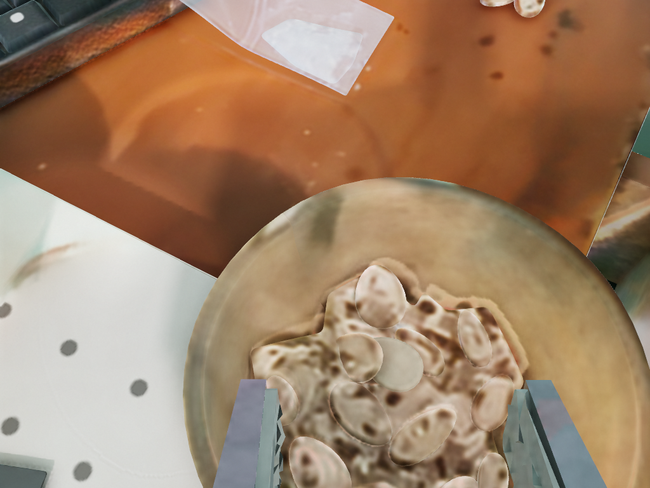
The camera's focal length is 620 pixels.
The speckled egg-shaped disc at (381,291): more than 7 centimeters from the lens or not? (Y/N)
Y.

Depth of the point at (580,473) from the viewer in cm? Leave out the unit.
9.1

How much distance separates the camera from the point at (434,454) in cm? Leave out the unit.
15.2

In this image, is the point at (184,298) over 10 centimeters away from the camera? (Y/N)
Y.

